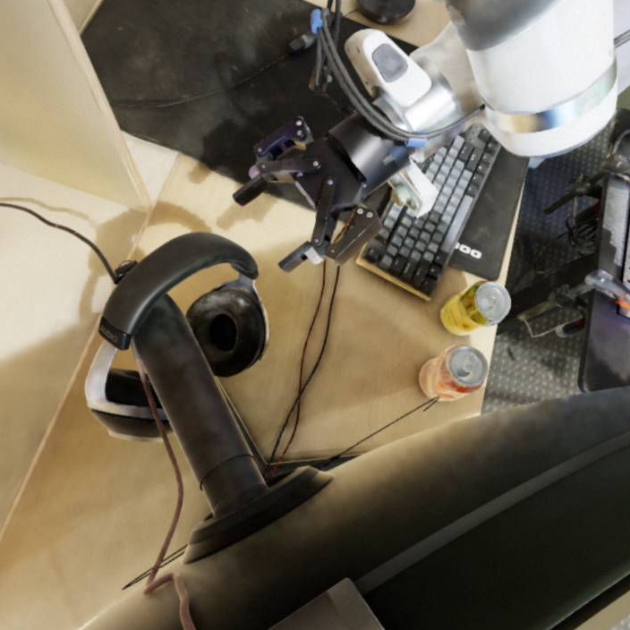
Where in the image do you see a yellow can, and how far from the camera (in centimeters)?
(480, 305), 65.1 centimeters

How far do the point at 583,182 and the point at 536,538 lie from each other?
960 mm

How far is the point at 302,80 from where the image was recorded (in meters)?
0.83

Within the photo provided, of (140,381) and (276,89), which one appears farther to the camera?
(276,89)

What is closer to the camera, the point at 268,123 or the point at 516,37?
the point at 516,37

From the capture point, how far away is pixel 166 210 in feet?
2.44

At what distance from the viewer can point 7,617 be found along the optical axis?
1.929 ft

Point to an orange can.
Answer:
(463, 361)

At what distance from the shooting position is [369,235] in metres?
0.45

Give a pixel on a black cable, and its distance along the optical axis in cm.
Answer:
[111, 273], 43.2 cm

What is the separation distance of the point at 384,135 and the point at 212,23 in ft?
1.88

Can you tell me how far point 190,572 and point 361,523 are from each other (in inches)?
4.66

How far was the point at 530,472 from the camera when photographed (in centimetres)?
22.1

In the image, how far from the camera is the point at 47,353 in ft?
2.14

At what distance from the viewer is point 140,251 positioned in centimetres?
72.1

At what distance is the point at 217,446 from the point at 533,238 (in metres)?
1.67

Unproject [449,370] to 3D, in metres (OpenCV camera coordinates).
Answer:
(0.175, 0.071, 0.617)

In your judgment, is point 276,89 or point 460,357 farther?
point 276,89

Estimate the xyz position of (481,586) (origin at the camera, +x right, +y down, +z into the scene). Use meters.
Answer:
(0.060, 0.099, 0.174)

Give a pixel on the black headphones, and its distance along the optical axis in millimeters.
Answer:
(235, 344), 568 millimeters

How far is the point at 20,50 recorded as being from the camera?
16.99 inches
